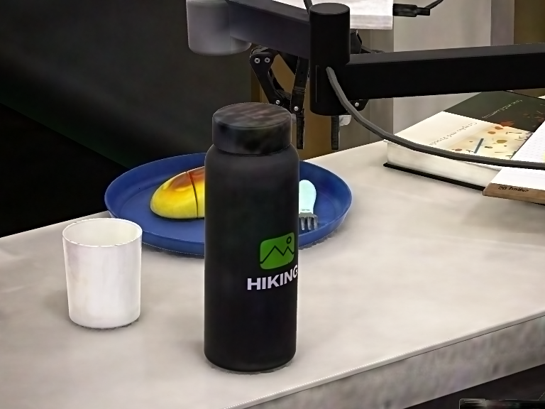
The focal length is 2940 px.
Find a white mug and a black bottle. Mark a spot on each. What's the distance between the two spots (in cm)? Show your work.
White mug: at (109, 304), depth ~ 265.3 cm
Black bottle: at (248, 210), depth ~ 251.2 cm
Gap in the image plane ~ 15.5 cm
Depth gap = 265.3 - 251.2 = 14.1 cm
Straight-line distance = sqrt(gap in the image plane**2 + depth gap**2) = sqrt(15.5**2 + 14.1**2) = 21.0 cm
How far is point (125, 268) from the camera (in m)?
2.647
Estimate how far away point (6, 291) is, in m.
2.747
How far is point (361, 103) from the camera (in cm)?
288.6
